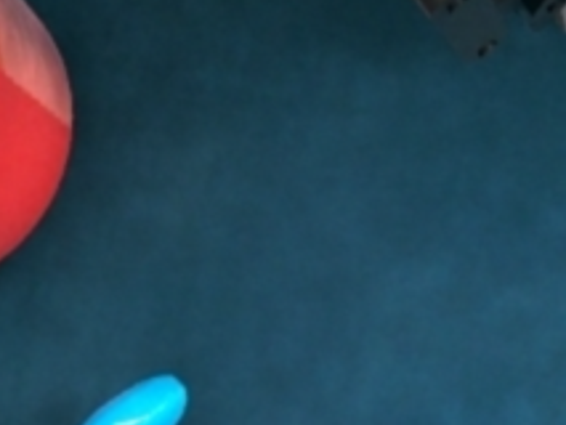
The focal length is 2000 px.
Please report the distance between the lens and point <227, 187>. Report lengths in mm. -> Point <227, 187> has a depth from the camera of 509 mm.
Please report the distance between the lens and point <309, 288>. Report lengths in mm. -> Point <309, 288> has a depth from the camera of 502 mm.
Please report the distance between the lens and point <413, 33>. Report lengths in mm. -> Point <413, 33> has a depth from the camera of 505 mm.
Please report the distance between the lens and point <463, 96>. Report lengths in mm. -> Point <463, 96> has a depth from the camera of 500 mm.
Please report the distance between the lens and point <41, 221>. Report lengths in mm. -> Point <41, 221> has a depth from the camera of 517 mm.
